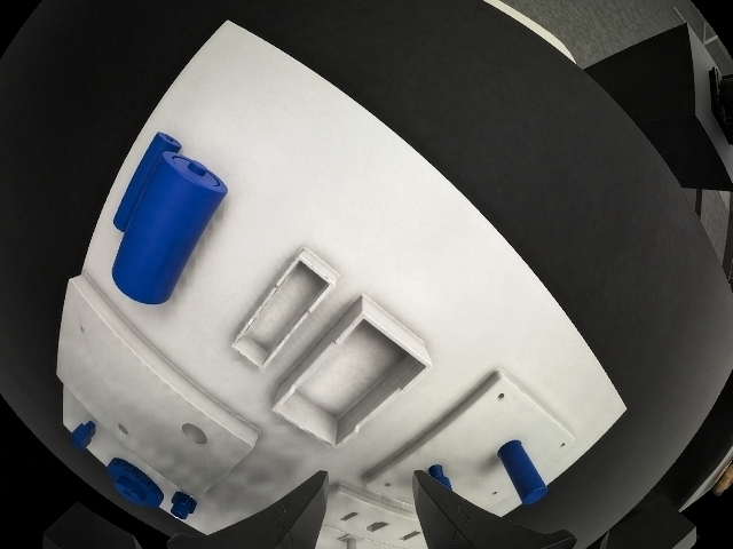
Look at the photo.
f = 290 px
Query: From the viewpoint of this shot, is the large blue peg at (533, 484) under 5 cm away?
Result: no
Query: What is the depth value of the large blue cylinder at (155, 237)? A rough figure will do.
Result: 9 cm
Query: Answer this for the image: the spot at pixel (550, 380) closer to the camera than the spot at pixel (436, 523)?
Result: no
